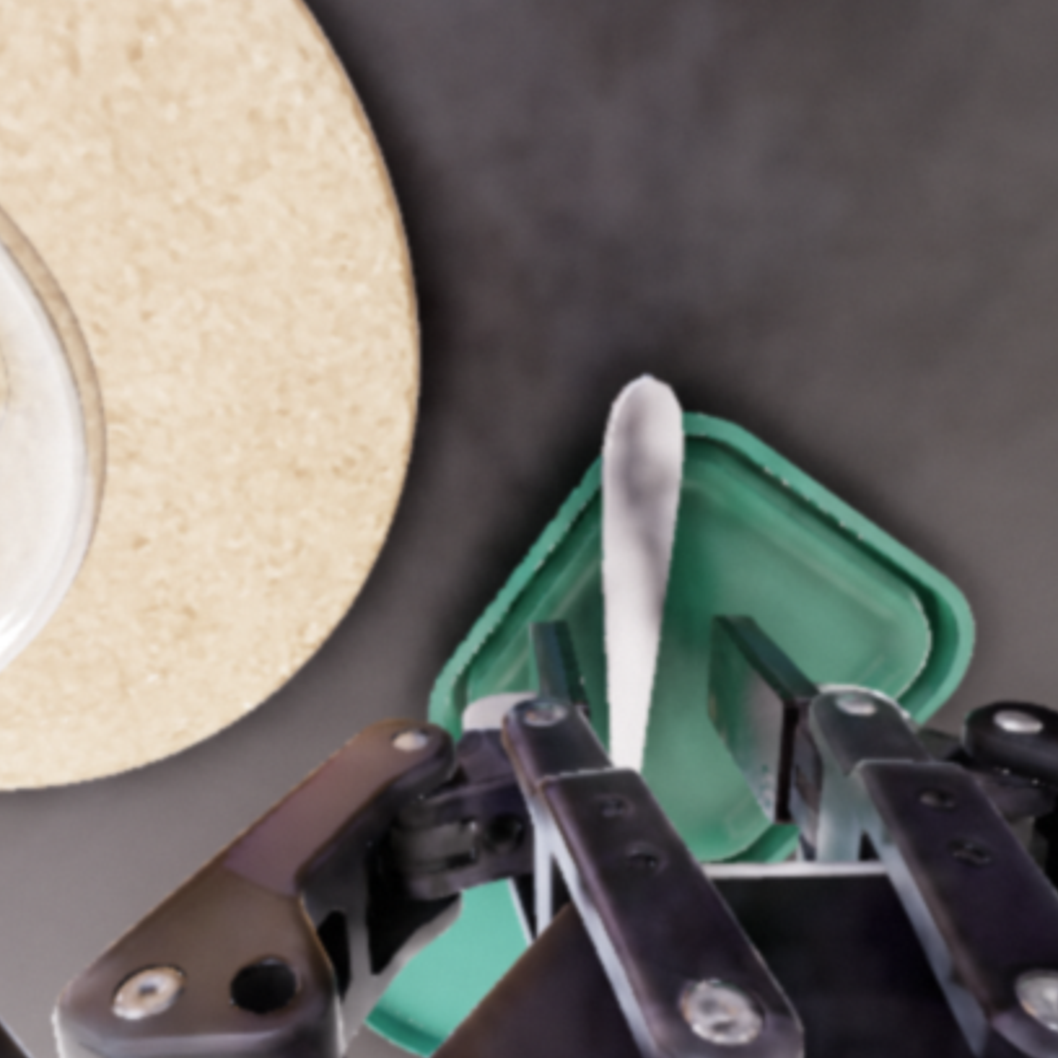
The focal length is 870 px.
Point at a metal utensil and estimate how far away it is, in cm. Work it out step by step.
Location: (628, 447)
Endpoints: (604, 574), (668, 574)
Size in pixels = 668 - 604 = 64 px
Physical size ≈ 1.1 cm
Depth = focal length × physical size / size in pixels = 870 × 1.1 / 64 = 15.0 cm
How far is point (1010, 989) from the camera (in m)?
0.067
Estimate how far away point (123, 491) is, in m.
0.156
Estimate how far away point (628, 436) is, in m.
0.144
